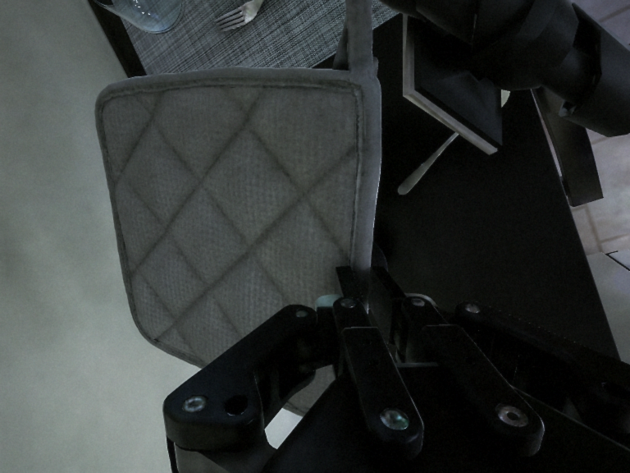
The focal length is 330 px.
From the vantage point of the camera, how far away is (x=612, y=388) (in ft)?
0.286

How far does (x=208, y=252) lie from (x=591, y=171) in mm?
1080

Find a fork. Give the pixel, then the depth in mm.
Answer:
(249,6), 446 mm

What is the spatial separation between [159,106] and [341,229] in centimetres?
13.9

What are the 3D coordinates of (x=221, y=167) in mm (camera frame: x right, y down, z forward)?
(-54, -40, 194)

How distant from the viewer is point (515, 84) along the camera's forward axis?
0.134ft

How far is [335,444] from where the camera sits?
0.235 ft

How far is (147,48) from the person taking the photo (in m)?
0.509

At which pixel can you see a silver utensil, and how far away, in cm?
[409, 181], 45.2 cm

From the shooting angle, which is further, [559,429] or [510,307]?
[510,307]

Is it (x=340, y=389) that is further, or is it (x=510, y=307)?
(x=510, y=307)

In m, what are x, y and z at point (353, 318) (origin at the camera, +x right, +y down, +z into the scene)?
(0.013, 0.028, 0.115)

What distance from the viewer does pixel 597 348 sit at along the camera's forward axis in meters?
0.447

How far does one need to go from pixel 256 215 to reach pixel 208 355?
12.4 centimetres

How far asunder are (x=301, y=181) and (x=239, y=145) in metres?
0.043

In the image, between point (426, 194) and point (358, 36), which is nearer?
point (358, 36)

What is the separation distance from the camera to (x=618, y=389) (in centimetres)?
8.6

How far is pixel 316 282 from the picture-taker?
0.596ft

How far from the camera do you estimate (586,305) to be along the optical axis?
0.435 metres
